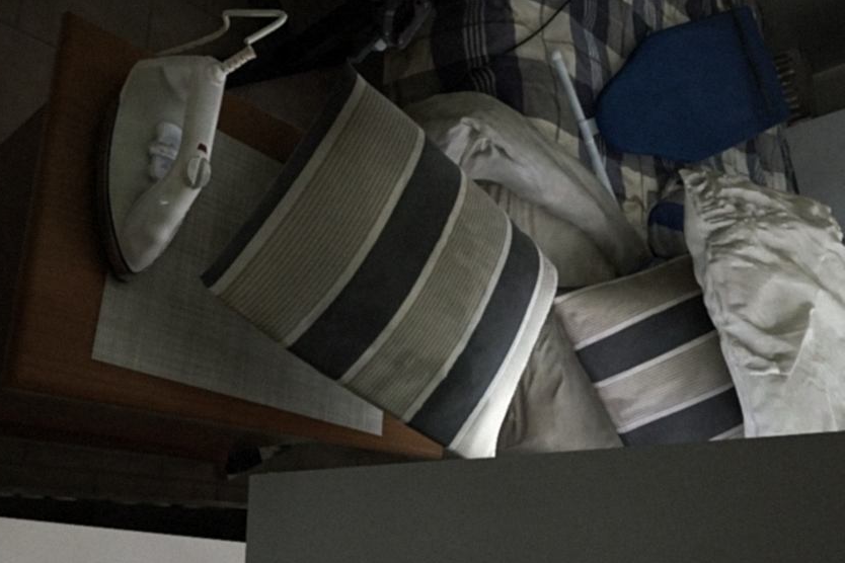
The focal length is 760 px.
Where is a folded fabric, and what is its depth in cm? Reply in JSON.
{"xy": [493, 144], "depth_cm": 138.5}
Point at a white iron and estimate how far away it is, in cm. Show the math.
Location: (145, 213)
Edges: (109, 271), (191, 55)
Apparent size = sqrt((191 - 109)^2 + (271 - 55)^2) = 231 px
True size ≈ 24.4 cm
Distance = focal length * true size / apparent size = 760 * 24.4 / 231 = 80.3 cm
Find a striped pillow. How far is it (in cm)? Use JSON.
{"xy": [398, 280], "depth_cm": 85.9}
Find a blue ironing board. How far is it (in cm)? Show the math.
Location: (655, 107)
Edges: (647, 35), (705, 159)
Apparent size = sqrt((705 - 647)^2 + (159 - 35)^2) = 137 px
True size ≈ 34.0 cm
Distance = focal length * true size / apparent size = 760 * 34.0 / 137 = 188.6 cm
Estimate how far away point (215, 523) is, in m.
1.58
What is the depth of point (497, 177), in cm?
145.2
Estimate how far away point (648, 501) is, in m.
0.46
